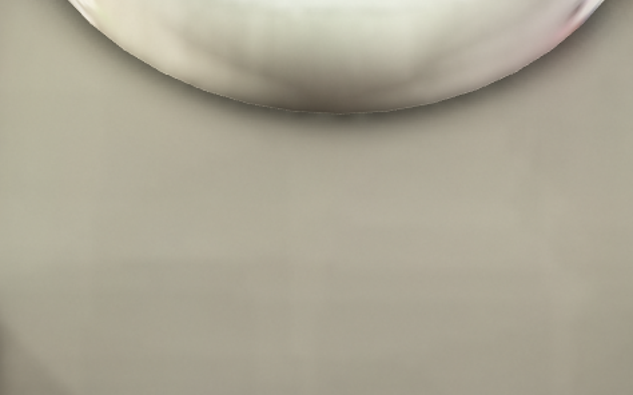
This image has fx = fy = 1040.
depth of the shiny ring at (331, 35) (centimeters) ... 5.6
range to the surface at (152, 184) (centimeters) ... 6.3
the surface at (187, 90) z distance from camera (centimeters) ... 6.5
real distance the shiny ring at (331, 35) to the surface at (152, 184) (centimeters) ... 1.5
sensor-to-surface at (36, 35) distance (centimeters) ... 6.7
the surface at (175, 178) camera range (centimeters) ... 6.3
